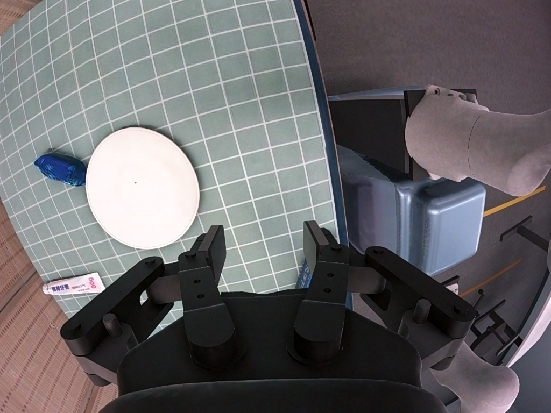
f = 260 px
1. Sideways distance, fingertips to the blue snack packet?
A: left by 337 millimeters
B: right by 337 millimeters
A
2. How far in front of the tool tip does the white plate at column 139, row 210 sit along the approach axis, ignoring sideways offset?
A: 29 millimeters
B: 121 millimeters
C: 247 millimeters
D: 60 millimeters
C
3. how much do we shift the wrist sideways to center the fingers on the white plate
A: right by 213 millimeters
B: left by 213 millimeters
B
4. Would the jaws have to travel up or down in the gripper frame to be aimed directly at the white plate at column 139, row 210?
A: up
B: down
B
